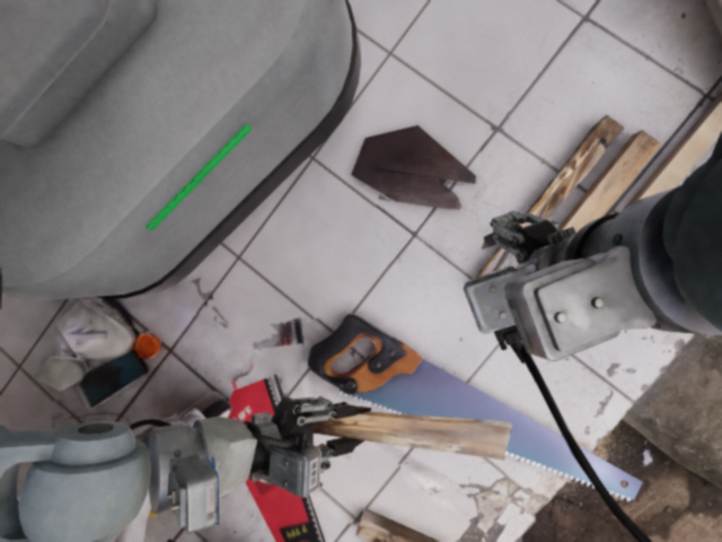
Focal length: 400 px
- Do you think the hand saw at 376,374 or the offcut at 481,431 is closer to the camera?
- the offcut
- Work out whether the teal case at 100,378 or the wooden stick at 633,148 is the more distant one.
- the teal case
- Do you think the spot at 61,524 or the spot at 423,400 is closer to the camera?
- the spot at 61,524
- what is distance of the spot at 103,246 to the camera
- 43.0 centimeters
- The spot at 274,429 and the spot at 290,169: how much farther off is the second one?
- 15.2 centimeters
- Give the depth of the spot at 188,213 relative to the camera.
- 48.3 centimeters
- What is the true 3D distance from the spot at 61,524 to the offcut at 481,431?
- 40.1 centimeters
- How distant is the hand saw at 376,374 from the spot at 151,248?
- 35.0 centimeters
